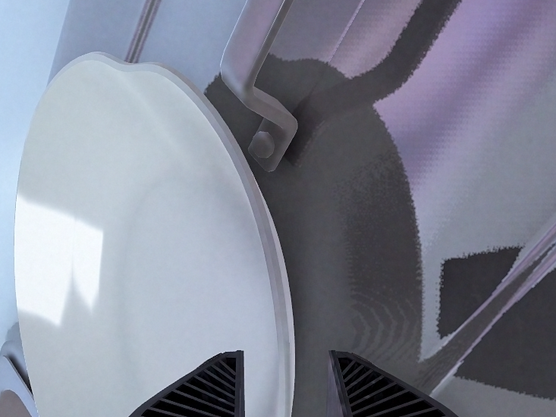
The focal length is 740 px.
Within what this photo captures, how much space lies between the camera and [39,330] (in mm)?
293

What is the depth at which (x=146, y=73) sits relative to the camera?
0.210m

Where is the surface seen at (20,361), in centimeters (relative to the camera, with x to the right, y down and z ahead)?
(-17.9, 10.7, 51.5)

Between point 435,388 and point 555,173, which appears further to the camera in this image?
point 435,388

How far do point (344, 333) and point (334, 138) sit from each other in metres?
0.057

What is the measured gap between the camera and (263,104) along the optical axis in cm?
19.3

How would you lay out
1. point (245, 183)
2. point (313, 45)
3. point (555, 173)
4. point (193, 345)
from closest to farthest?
point (555, 173)
point (245, 183)
point (313, 45)
point (193, 345)

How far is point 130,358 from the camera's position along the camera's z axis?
0.968 feet

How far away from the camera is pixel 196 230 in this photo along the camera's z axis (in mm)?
253

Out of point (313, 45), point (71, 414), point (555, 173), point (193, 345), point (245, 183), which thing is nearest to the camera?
point (555, 173)

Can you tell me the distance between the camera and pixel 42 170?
0.270 meters

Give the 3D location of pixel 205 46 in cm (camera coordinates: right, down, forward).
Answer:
(-2.4, -5.3, 24.4)

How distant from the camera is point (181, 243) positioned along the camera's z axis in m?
0.260

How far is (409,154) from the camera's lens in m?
0.194

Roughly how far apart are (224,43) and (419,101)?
7.6 centimetres

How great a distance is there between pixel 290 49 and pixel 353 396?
0.104 metres

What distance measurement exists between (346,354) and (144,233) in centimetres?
11.8

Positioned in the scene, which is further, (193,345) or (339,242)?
(193,345)

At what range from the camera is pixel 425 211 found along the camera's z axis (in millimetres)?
194

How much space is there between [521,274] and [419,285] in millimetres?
29

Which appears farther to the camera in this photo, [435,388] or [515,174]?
[435,388]

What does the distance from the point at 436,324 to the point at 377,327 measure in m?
0.020

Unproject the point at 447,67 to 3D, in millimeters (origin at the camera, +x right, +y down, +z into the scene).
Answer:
(41, -35, 183)
